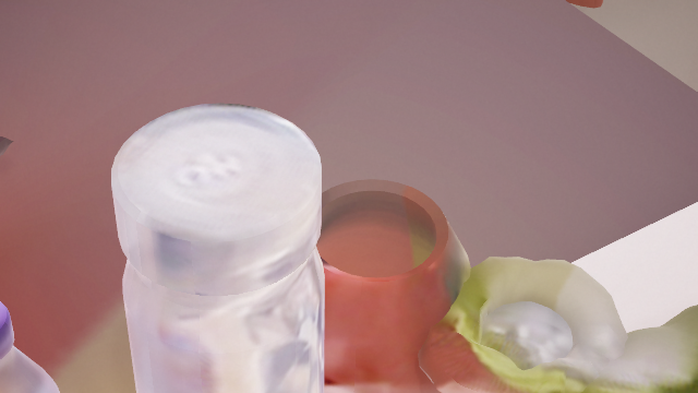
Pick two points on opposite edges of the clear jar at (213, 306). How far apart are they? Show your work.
Physical span ≈ 8.3 cm
Edges: (125, 314), (324, 298)
Span in the image = sqrt((324 - 125)^2 + (314 - 298)^2) = 200 px
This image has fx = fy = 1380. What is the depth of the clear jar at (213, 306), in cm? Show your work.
Depth = focal length * physical span / span in the image = 1380 * 8.3 / 200 = 57.3 cm
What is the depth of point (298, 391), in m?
0.59
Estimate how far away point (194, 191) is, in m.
0.53
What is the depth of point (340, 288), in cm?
64.7
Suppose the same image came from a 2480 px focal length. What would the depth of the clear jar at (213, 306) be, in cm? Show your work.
Depth = focal length * physical span / span in the image = 2480 * 8.3 / 200 = 102.9 cm
